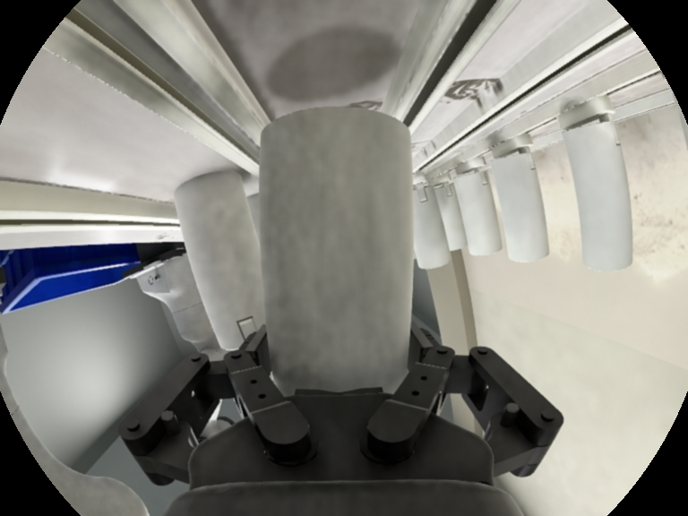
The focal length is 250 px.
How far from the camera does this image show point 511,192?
0.31 metres

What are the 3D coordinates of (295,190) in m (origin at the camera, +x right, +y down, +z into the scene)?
(-0.018, -0.025, 0.089)

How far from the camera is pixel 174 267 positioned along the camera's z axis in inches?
21.89

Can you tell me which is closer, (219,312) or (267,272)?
(267,272)

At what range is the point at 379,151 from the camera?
0.09 meters

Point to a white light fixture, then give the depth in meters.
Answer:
(519, 235), 0.322 meters

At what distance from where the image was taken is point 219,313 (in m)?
0.21

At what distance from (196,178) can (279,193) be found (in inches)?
6.21

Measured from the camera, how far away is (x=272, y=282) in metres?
0.10

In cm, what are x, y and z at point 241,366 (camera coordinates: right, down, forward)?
(-4.2, 4.4, 9.1)

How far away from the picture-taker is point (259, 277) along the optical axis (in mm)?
227

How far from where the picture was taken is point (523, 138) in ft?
0.90

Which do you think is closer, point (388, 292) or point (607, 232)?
point (388, 292)

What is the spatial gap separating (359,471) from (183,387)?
0.07m

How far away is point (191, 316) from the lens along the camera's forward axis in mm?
579

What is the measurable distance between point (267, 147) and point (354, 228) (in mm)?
51

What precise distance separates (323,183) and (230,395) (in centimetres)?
9.8

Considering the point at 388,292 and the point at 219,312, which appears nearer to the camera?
the point at 388,292
